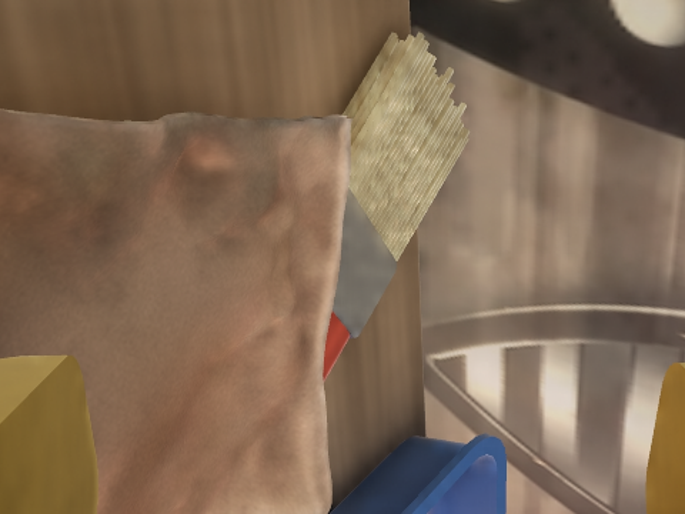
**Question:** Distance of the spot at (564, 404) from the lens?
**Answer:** around 19.5 inches

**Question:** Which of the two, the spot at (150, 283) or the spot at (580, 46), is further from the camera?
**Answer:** the spot at (580, 46)

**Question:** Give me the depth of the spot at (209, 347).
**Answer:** around 9.4 inches

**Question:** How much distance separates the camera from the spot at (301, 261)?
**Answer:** around 10.3 inches

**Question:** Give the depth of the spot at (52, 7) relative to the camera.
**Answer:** around 8.8 inches

